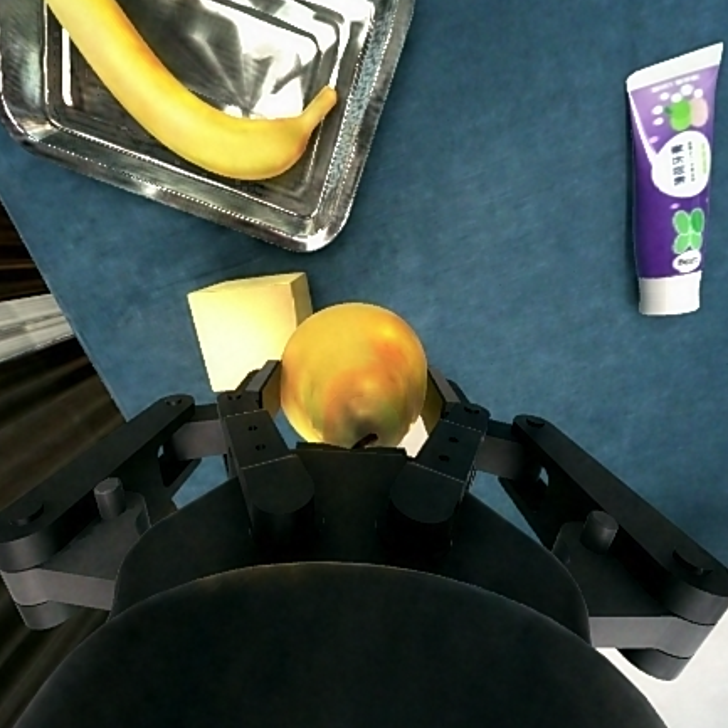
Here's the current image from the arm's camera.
Does the yellow banana near (179, 113) sit beyond the 37 cm mark from the camera? Reply YES or NO.
NO.

As seen in the photo, which lies farther from the camera: the toothpaste tube near (680, 207) or the yellow pear near (375, 394)?
The toothpaste tube.

Which one is more distant from the lens: the point at (14, 636) or the point at (288, 296)?
The point at (14, 636).

What distance separates the point at (286, 478) from the camera? A rough figure will do.
6 cm.

Depth of the point at (313, 9) from the viewer? A rough figure will do.
20 cm.

